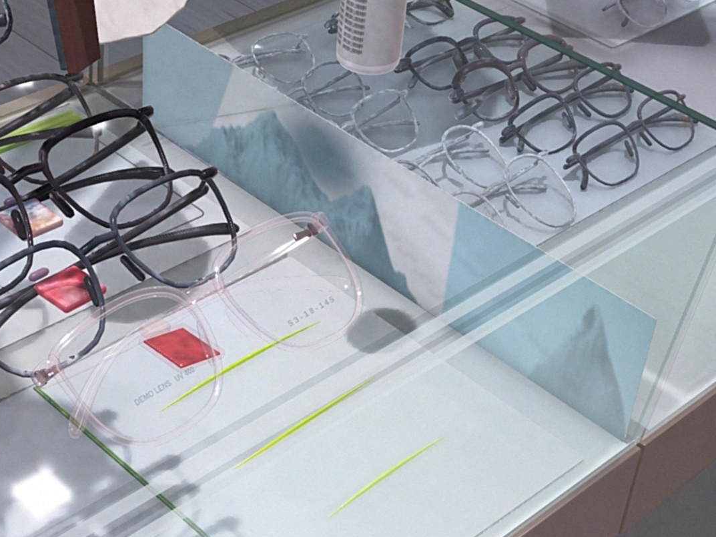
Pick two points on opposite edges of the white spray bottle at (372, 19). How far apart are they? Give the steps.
Actual size ~ 3.3 cm
Endpoints: (339, 16), (404, 22)
Apparent size = sqrt((404 - 339)**2 + (22 - 16)**2) = 65 px
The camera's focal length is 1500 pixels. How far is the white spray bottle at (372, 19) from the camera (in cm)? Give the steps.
Depth = focal length * actual size / apparent size = 1500 * 3.3 / 65 = 76.2 cm
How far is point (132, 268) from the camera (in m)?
0.59
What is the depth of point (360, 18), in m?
0.73
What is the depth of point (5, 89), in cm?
65.5
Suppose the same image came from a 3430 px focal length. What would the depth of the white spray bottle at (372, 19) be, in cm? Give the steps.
Depth = focal length * actual size / apparent size = 3430 * 3.3 / 65 = 174.1 cm
